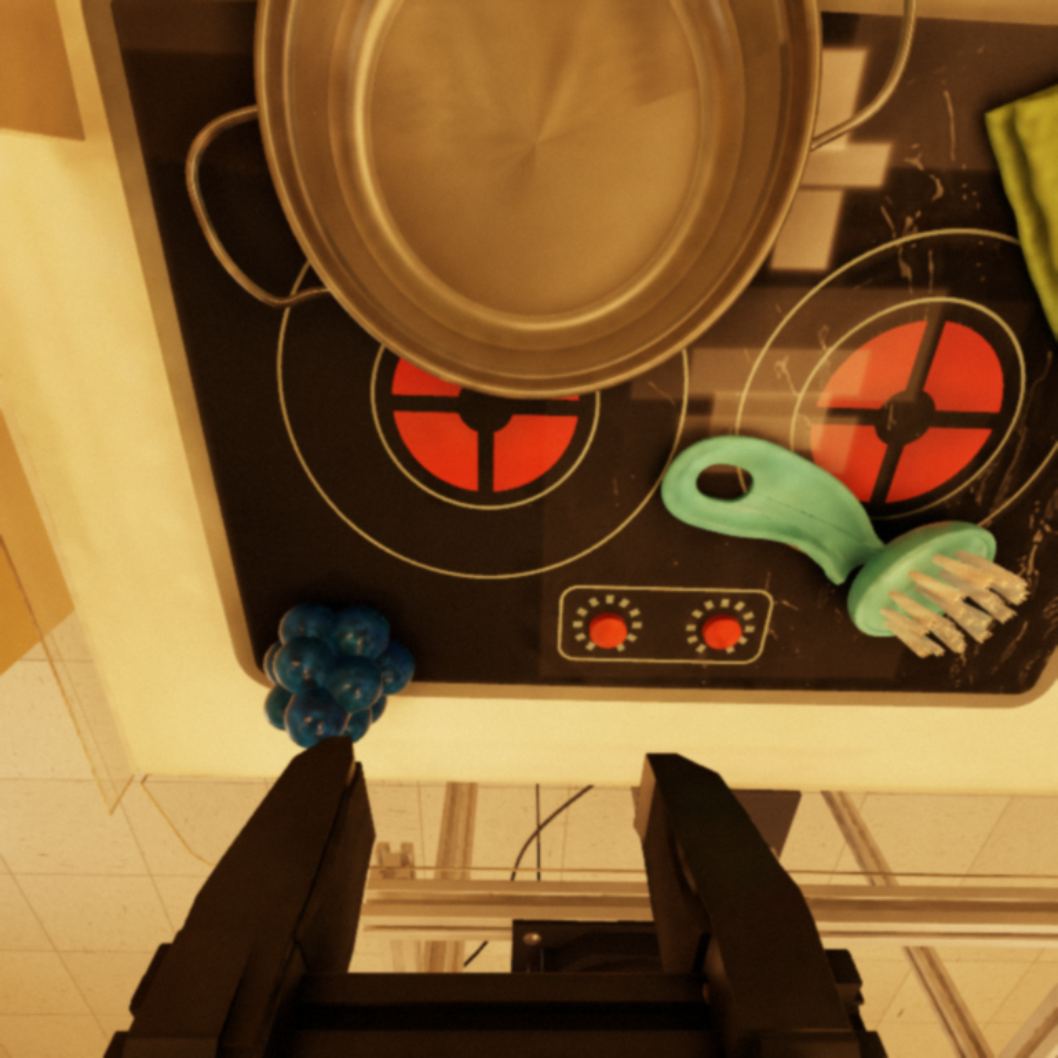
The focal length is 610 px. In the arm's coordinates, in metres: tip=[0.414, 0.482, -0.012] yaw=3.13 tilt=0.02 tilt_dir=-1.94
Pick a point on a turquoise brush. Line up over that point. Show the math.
Turquoise brush: at (907, 593)
Spot straight below the gripper: (513, 578)
Offset right in the picture ≈ 0.110 m
Offset up in the picture ≈ 0.005 m (measured in the arm's xy plane; from this camera angle, the point appears below the landing spot)
Picture right, in the arm's axes = (cos(yaw), sin(yaw)) = (cos(3.13), sin(3.13)) = (-1.000, 0.012)
Picture up, in the arm's axes = (-sin(yaw), cos(yaw)) = (-0.012, -1.000)
Move = offset right × picture right + offset up × picture up = 0.110 × (-1.000, 0.012) + 0.005 × (-0.012, -1.000) = (-0.110, -0.004) m
Goal = tip + move = (0.414, 0.482) + (-0.110, -0.004) = (0.304, 0.478) m
Distance to move = √((-0.110)² + (-0.004)²) = 0.110 m
Already lined up (within 0.02 m)? 0.110 ≥ 0.02, so no
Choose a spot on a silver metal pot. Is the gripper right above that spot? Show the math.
Silver metal pot: at (553, 120)
Spot straight below the gripper: (513, 578)
Offset right in the picture ≈ 0.010 m
Offset up in the picture ≈ 0.117 m
Picture right, in the arm's axes = (cos(yaw), sin(yaw)) = (cos(3.13), sin(3.13)) = (-1.000, 0.012)
Picture up, in the arm's axes = (-sin(yaw), cos(yaw)) = (-0.012, -1.000)
Move = offset right × picture right + offset up × picture up = 0.010 × (-1.000, 0.012) + 0.117 × (-0.012, -1.000) = (-0.011, -0.117) m
Goal = tip + move = (0.414, 0.482) + (-0.011, -0.117) = (0.403, 0.365) m
Distance to move = √((-0.011)² + (-0.117)²) = 0.118 m
Lined up (within 0.02 m)? 0.118 ≥ 0.02, so no
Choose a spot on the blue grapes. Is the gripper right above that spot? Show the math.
Blue grapes: at (321, 689)
Spot straight below the gripper: (513, 578)
Offset right in the picture ≈ -0.056 m
Offset up in the picture ≈ -0.023 m
Picture right, in the arm's axes = (cos(yaw), sin(yaw)) = (cos(3.13), sin(3.13)) = (-1.000, 0.012)
Picture up, in the arm's axes = (-sin(yaw), cos(yaw)) = (-0.012, -1.000)
Move = offset right × picture right + offset up × picture up = -0.056 × (-1.000, 0.012) + (-0.023) × (-0.012, -1.000) = (0.056, 0.022) m
Goal = tip + move = (0.414, 0.482) + (0.056, 0.022) = (0.470, 0.504) m
Distance to move = √(0.056² + 0.022²) = 0.060 m
Lined up (within 0.02 m)? 0.060 ≥ 0.02, so no
